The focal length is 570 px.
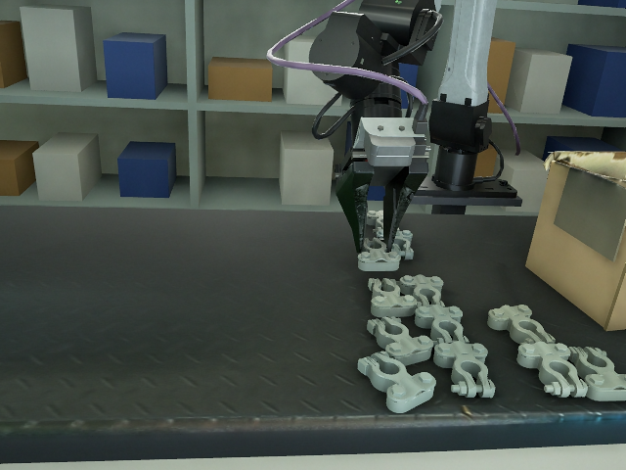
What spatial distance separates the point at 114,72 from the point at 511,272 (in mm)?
1662

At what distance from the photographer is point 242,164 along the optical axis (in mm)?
2482

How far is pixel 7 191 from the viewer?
2129 millimetres

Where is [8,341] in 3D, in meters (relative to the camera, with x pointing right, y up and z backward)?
(-0.268, -0.093, -0.504)

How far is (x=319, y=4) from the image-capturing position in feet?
7.385

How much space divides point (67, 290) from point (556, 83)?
206.0 cm

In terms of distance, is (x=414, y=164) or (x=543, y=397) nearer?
(x=543, y=397)

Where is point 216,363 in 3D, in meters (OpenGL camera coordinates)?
(-0.083, -0.111, -0.492)

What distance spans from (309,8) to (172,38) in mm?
551

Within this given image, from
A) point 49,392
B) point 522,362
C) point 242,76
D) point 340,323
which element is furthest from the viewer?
point 242,76

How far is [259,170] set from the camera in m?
2.502

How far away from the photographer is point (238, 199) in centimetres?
225.4

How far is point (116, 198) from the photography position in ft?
7.164

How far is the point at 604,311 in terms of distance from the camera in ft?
1.913

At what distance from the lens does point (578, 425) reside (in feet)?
1.514

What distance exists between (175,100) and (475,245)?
59.48 inches

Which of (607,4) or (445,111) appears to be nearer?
(445,111)

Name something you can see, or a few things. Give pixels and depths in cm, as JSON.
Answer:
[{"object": "battery terminal clamp", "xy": [529, 330], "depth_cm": 54.3}]
